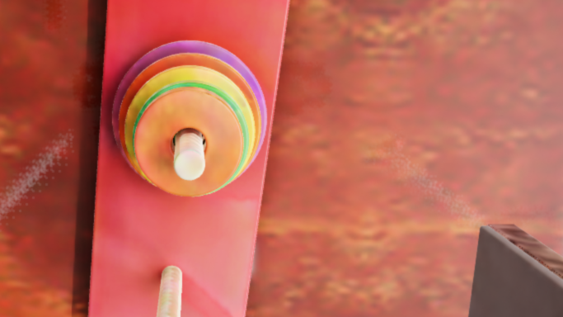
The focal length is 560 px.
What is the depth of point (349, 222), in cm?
21.6
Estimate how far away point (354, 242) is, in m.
0.22
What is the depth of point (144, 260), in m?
0.21
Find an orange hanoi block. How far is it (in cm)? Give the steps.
Location: (219, 137)
Edge pixels: (189, 86), (189, 196)
Apparent size = 196 - 86 = 110 px
Physical size ≈ 3.1 cm
Depth = focal length × physical size / apparent size = 560 × 3.1 / 110 = 15.8 cm
